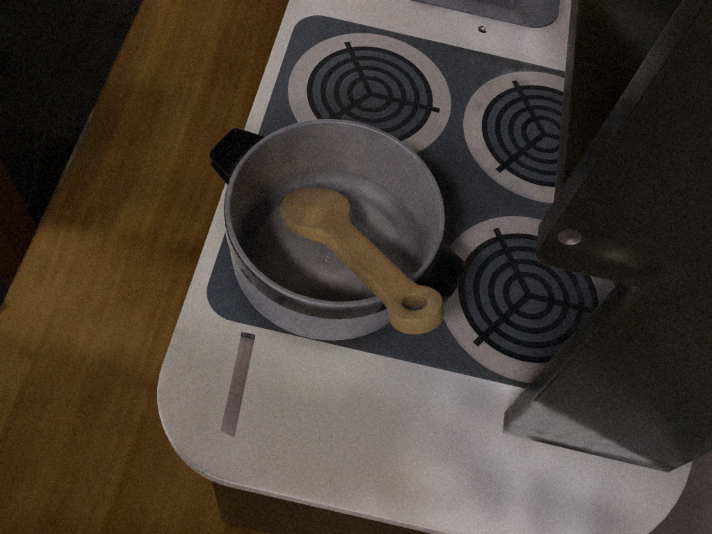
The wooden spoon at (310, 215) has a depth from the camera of 0.46 m.
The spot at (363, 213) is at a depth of 0.49 m.
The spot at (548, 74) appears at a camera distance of 0.57 m.
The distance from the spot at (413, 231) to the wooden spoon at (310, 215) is 0.07 m.
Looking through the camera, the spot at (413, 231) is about 0.48 m away.
